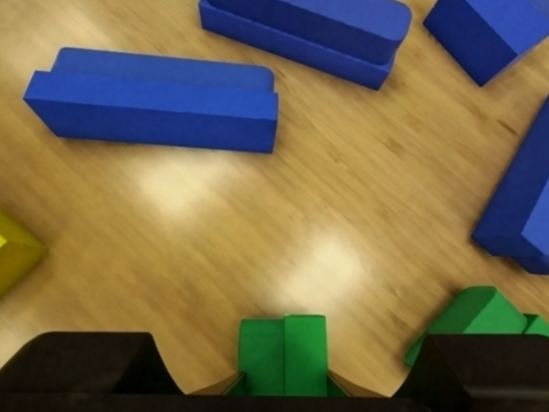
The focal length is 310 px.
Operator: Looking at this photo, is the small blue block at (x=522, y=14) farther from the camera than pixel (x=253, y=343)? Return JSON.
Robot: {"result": true}
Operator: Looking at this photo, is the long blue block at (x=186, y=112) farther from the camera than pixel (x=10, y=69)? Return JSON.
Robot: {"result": false}
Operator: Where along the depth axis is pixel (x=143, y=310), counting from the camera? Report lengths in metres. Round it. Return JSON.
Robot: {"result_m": 0.16}
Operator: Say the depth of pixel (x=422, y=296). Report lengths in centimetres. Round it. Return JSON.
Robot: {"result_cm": 18}
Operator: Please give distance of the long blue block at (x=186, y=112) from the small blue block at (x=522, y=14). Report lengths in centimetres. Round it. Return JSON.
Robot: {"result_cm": 22}
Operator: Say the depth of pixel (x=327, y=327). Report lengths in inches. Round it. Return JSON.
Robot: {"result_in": 7}
